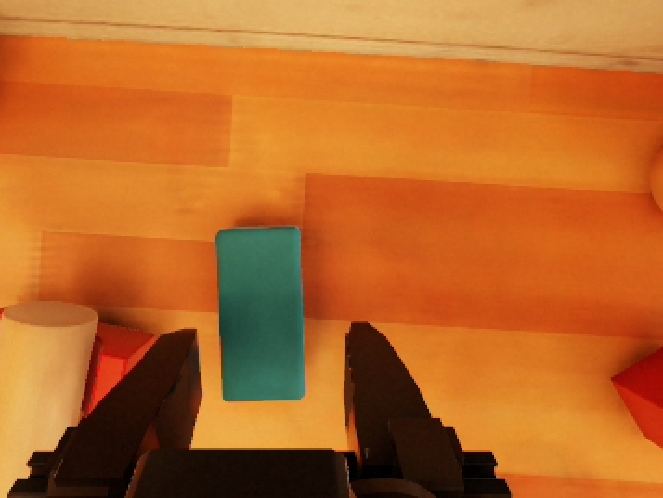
**Question:** Planning a pinch grasp on the blue block at (x=268, y=333): how wide is it (inches)? Answer in JSON.
**Answer:** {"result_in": 1.1}

**Question:** Need to know how long the blue block at (x=268, y=333) is before moving on. (Unit: inches) Answer in JSON.
**Answer:** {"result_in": 2.4}

